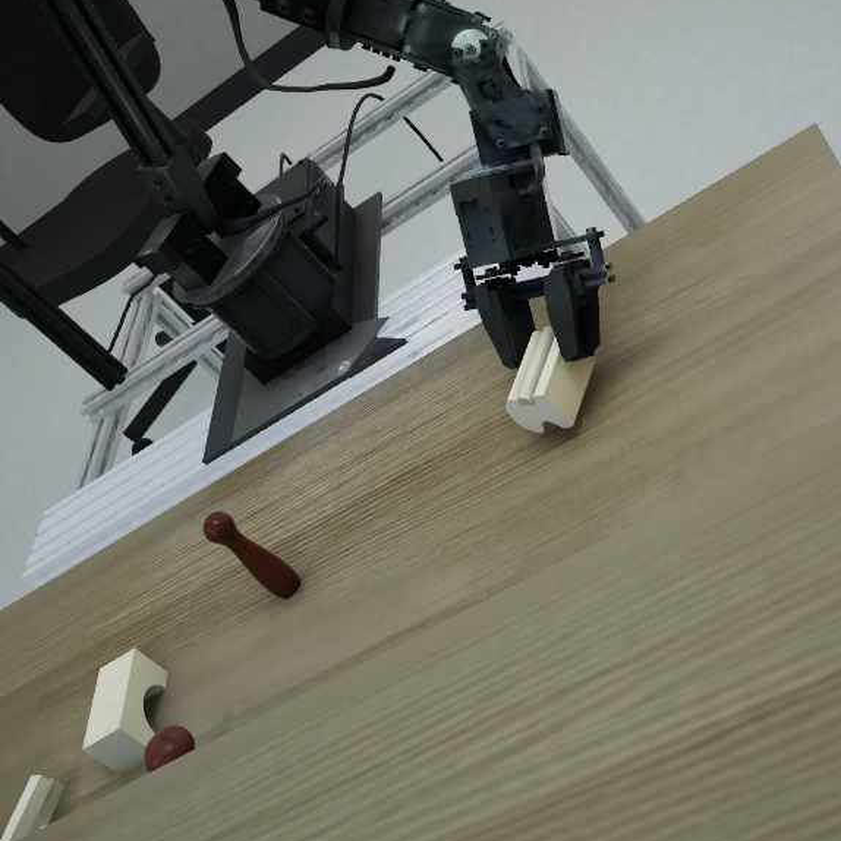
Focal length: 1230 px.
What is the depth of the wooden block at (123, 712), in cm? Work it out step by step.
Real size ≈ 6.9 cm
Opposite edges: (111, 769), (138, 650)
Apparent size = √((138 − 111)² + (769 − 650)²) = 122 px
Distance from the camera = focal length × real size ÷ apparent size = 1230 × 6.9 ÷ 122 = 69.6 cm
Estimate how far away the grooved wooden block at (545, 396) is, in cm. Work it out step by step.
Real size ≈ 4.6 cm
Opposite edges: (534, 430), (561, 353)
Apparent size = √((561 − 534)² + (430 − 353)²) = 82 px
Distance from the camera = focal length × real size ÷ apparent size = 1230 × 4.6 ÷ 82 = 69.0 cm
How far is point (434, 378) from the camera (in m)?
0.801
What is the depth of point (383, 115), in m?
1.221
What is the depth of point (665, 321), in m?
0.691
